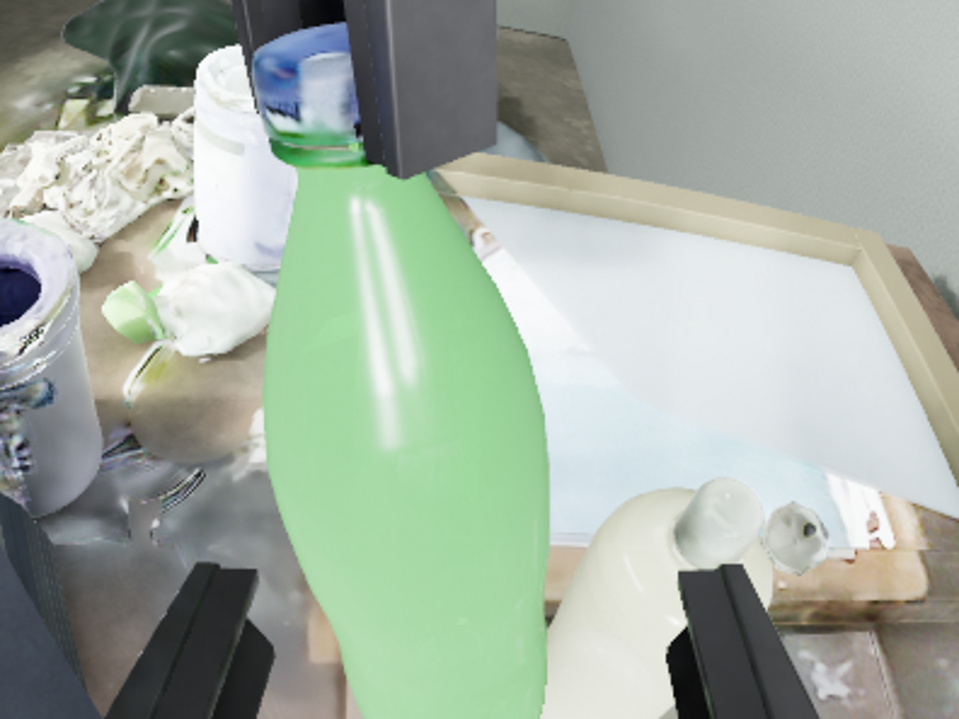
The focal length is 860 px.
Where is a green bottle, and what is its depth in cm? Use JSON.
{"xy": [408, 403], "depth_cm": 17.8}
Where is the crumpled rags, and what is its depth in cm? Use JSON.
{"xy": [105, 204], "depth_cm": 65.1}
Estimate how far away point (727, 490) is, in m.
0.336
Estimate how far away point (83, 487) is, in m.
0.498
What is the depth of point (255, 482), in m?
0.539
